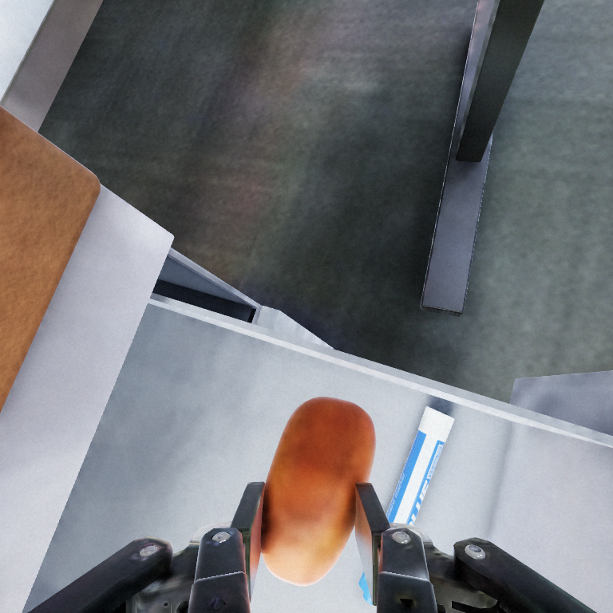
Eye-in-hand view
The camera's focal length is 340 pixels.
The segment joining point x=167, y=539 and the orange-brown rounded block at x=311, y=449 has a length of 0.182m.
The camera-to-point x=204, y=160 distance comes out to 0.768m.
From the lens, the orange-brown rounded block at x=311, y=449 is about 0.152m away.
